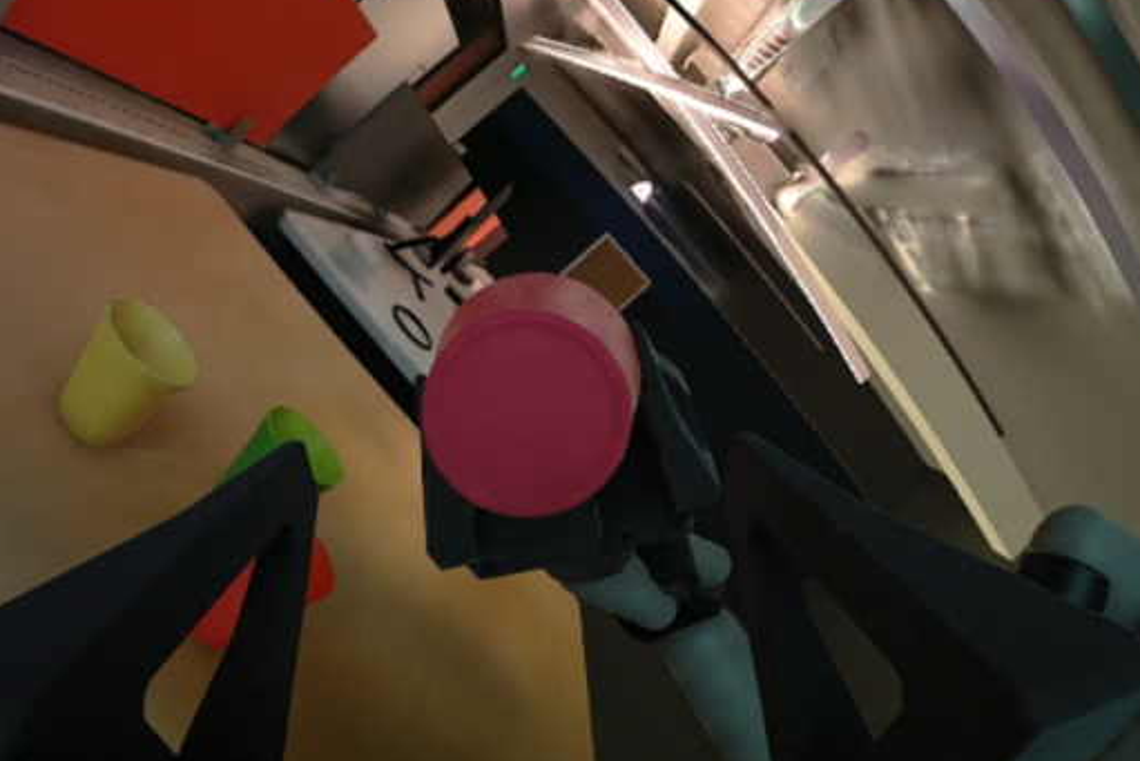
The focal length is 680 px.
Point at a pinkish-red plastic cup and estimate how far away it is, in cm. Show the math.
Location: (570, 373)
Opposite edges: (431, 371), (630, 418)
Span in pixels = √((630 − 431)² + (418 − 371)²) = 204 px
True span ≈ 5.1 cm
Depth = focal length × true span / span in pixels = 680 × 5.1 / 204 = 17.0 cm
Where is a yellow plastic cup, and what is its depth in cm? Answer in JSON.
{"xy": [141, 340], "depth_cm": 42.0}
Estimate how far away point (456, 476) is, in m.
0.169
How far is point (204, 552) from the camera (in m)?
0.073
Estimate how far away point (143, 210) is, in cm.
71.3
